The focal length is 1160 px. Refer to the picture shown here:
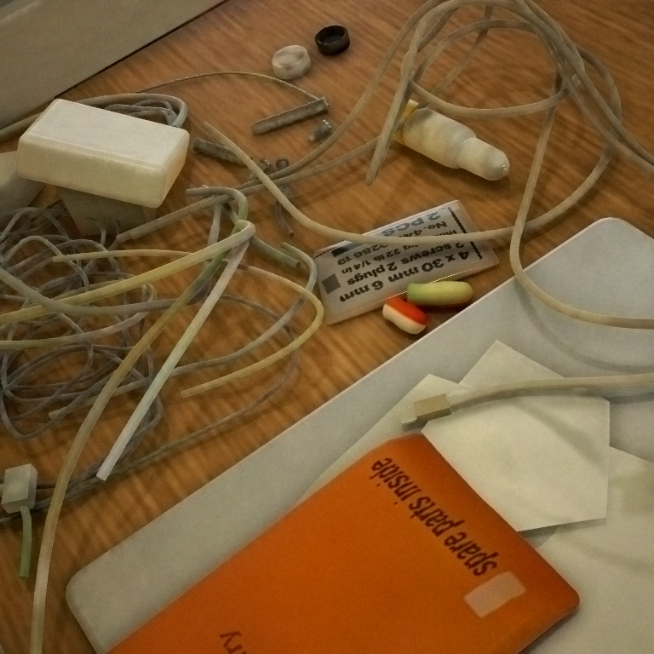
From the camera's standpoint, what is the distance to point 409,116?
0.583 meters

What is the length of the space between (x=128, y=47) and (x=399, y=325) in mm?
319

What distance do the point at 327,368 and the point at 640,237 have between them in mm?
146

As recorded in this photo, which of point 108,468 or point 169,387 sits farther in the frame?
point 169,387

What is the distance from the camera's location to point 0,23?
676 millimetres

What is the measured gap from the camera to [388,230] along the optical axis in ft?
1.818

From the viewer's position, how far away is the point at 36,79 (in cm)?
70.6

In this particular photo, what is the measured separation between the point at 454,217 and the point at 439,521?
0.619 ft

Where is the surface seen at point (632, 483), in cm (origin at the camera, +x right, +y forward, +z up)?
(10.7, 40.9, -5.5)

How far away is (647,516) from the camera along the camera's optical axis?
0.398 metres

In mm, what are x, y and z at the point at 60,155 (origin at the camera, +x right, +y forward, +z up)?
(-130, 570, 84)

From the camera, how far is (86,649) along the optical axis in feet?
1.460

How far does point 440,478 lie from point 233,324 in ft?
0.521

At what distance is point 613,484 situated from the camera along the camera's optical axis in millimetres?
412

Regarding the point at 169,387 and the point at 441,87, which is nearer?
the point at 169,387

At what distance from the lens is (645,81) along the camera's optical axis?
1.939ft

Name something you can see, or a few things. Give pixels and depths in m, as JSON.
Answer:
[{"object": "loose sheet", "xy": [515, 452], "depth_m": 0.428}, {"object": "tangled cables", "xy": [18, 480], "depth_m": 0.484}, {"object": "white rectangular adapter", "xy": [105, 158], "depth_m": 0.570}, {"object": "pale yellow-green capsule", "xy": [447, 294], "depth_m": 0.510}, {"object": "small whitish cylinder", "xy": [284, 60], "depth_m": 0.667}]

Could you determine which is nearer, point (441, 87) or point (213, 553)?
point (213, 553)
